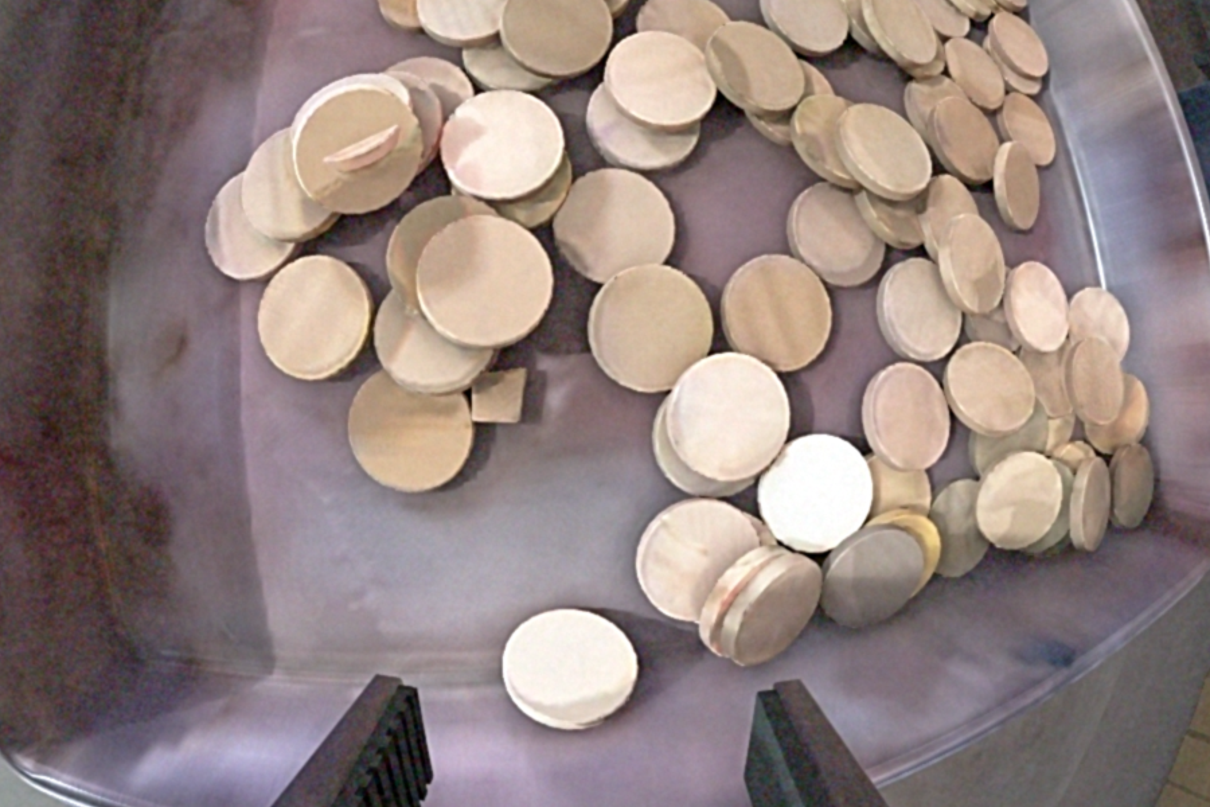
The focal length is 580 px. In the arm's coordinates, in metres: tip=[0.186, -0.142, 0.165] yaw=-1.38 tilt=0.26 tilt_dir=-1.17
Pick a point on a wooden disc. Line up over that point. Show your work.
Wooden disc: pixel (541, 665)
Spot straight below the gripper: (526, 573)
Gap right in the image ≈ 0.001 m
Gap up in the image ≈ -0.018 m
Image right, in the arm's axes = (cos(yaw), sin(yaw)) = (cos(-1.38), sin(-1.38)) = (0.190, -0.982)
Image up, in the arm's axes = (-sin(yaw), cos(yaw)) = (0.982, 0.190)
Move = gap right * image right + gap up * image up = 0.001 * (0.190, -0.982) + (-0.018) * (0.982, 0.190) = (-0.017, -0.004) m
Goal = tip + move = (0.186, -0.142) + (-0.017, -0.004) = (0.169, -0.146) m
Distance to move = sqrt((-0.017)^2 + (-0.004)^2) = 0.017 m
Already lined up (within 0.02 m)? 0.017 < 0.02, so yes
